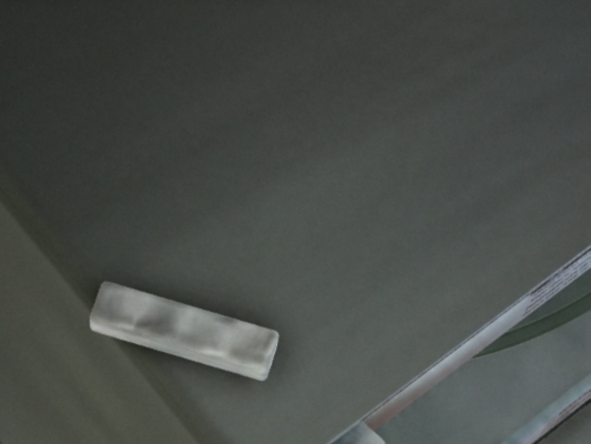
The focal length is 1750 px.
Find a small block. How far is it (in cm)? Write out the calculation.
Pixel: (214, 343)
Opposite edges: (94, 304), (273, 357)
Apparent size = sqrt((273 - 94)^2 + (357 - 304)^2) = 187 px
Real size ≈ 4.8 cm
Depth = focal length * real size / apparent size = 1750 * 4.8 / 187 = 44.9 cm
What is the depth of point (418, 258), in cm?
46.6
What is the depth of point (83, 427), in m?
0.563
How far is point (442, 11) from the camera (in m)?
0.495
